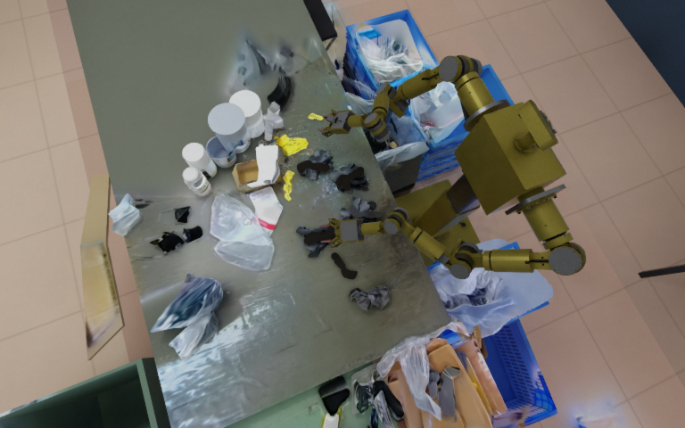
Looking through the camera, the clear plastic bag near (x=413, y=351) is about 4.9 ft away.
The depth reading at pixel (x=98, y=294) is 5.2 ft.
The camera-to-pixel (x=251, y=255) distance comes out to 5.4 ft.
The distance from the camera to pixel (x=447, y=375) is 5.0 ft.
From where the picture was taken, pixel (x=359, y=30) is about 7.6 ft away.
